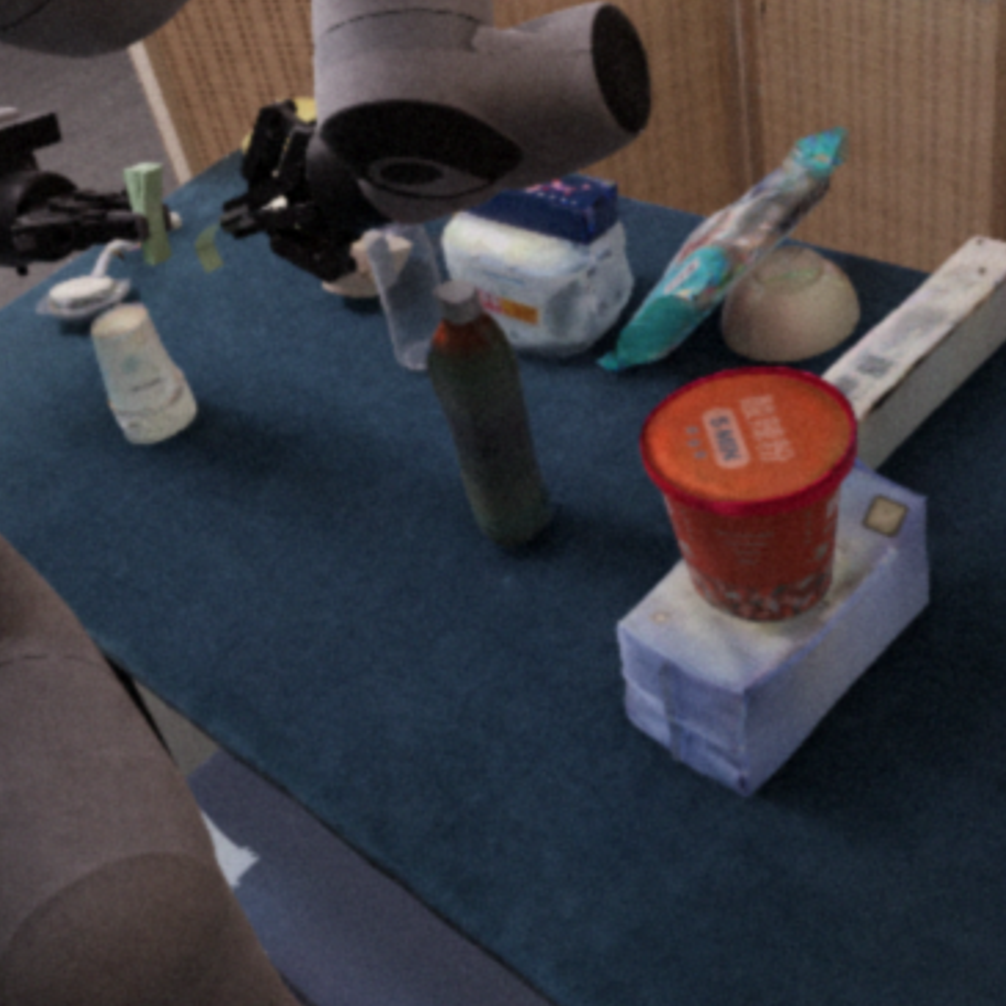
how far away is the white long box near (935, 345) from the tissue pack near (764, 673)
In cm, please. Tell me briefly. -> I'd say 34.6 cm.
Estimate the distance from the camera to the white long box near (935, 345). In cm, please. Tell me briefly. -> I'd say 102.2 cm.
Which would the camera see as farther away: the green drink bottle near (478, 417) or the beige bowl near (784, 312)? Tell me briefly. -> The beige bowl is farther.
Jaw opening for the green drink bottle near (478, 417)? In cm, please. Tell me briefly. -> It's about 6.0 cm across.
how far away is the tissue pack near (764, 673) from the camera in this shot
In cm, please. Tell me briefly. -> Roughly 80.9 cm.
